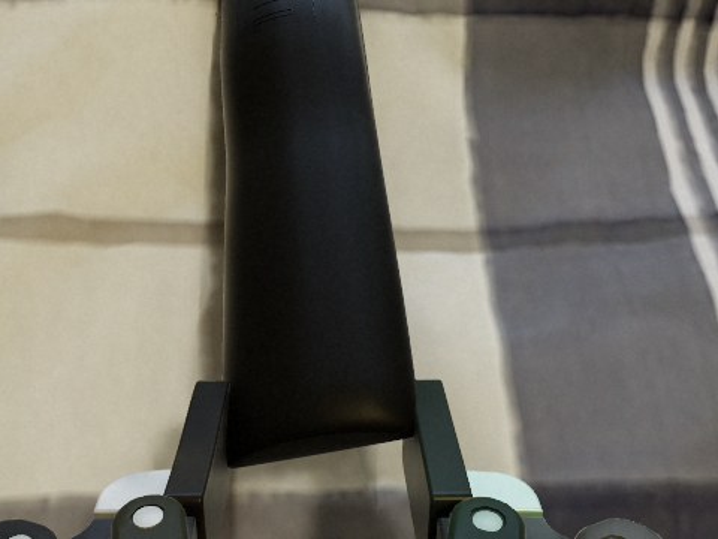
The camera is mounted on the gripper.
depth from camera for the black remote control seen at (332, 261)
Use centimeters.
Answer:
Roughly 16.6 cm.
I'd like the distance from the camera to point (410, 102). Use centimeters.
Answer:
Roughly 25.8 cm.
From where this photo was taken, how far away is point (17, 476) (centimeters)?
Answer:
Roughly 20.3 cm.
